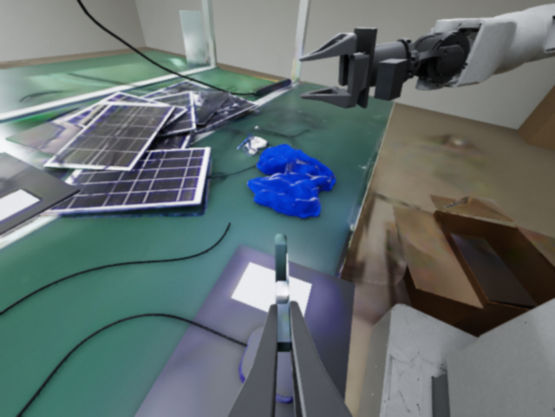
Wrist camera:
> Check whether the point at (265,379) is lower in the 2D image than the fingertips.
Yes.
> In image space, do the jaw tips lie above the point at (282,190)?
No.
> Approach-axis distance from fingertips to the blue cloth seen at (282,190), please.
11.0 inches.
